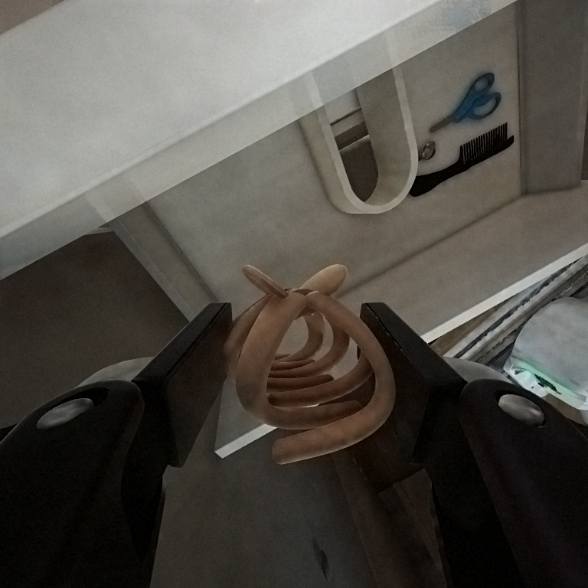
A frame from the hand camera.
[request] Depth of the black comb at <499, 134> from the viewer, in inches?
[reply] approx. 15.3 in
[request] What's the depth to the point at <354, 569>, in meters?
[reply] approx. 0.521 m
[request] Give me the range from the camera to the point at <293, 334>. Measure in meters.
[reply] approx. 0.400 m
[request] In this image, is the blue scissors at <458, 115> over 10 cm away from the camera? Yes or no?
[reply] yes
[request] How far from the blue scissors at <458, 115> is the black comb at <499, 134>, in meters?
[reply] approx. 0.100 m
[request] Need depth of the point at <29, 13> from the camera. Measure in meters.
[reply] approx. 0.115 m
